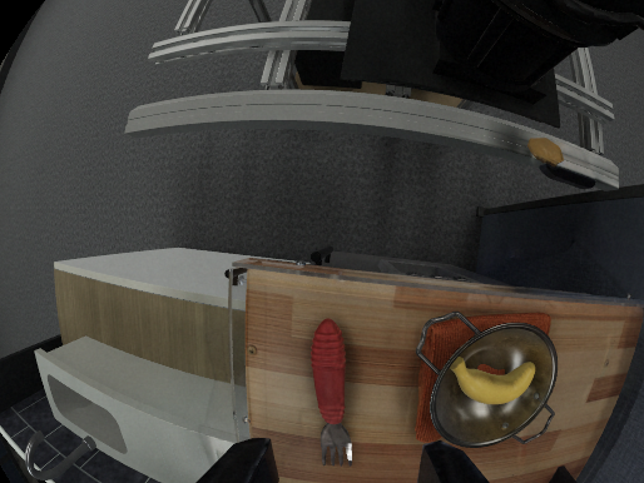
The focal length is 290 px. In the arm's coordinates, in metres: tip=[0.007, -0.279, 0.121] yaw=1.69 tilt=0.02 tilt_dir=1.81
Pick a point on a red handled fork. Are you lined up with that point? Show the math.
Red handled fork: pixel (325, 378)
Going straight down, the gripper lands at: (352, 344)
Offset right in the image ~ -0.018 m
Offset up in the image ~ -0.019 m
Image right, in the arm's axes = (cos(yaw), sin(yaw)) = (cos(1.69), sin(1.69)) = (-0.119, 0.993)
Image up, in the arm's axes = (-sin(yaw), cos(yaw)) = (-0.993, -0.119)
Move = offset right * image right + offset up * image up = -0.018 * (-0.119, 0.993) + (-0.019) * (-0.993, -0.119) = (0.021, -0.016) m
New position = tip + move = (0.007, -0.279) + (0.021, -0.016) = (0.028, -0.295) m
Length of the move = sqrt(0.021**2 + (-0.016)**2) = 0.026 m
Lined up (within 0.02 m)? 0.026 >= 0.02, so no
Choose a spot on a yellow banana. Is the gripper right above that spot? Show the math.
Yellow banana: pixel (506, 391)
Going straight down, the gripper lands at: (352, 344)
Offset right in the image ~ 0.106 m
Offset up in the image ~ -0.029 m
Image right, in the arm's axes = (cos(yaw), sin(yaw)) = (cos(1.69), sin(1.69)) = (-0.119, 0.993)
Image up, in the arm's axes = (-sin(yaw), cos(yaw)) = (-0.993, -0.119)
Move = offset right * image right + offset up * image up = 0.106 * (-0.119, 0.993) + (-0.029) * (-0.993, -0.119) = (0.016, 0.109) m
New position = tip + move = (0.007, -0.279) + (0.016, 0.109) = (0.023, -0.170) m
Length of the move = sqrt(0.016**2 + 0.109**2) = 0.110 m
Lined up (within 0.02 m)? 0.110 >= 0.02, so no
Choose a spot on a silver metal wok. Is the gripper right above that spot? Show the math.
Silver metal wok: pixel (508, 353)
Going straight down, the gripper lands at: (352, 344)
Offset right in the image ~ 0.116 m
Offset up in the image ~ -0.009 m
Image right, in the arm's axes = (cos(yaw), sin(yaw)) = (cos(1.69), sin(1.69)) = (-0.119, 0.993)
Image up, in the arm's axes = (-sin(yaw), cos(yaw)) = (-0.993, -0.119)
Move = offset right * image right + offset up * image up = 0.116 * (-0.119, 0.993) + (-0.009) * (-0.993, -0.119) = (-0.005, 0.116) m
New position = tip + move = (0.007, -0.279) + (-0.005, 0.116) = (0.002, -0.163) m
Length of the move = sqrt((-0.005)**2 + 0.116**2) = 0.116 m
Lined up (within 0.02 m)? 0.116 >= 0.02, so no
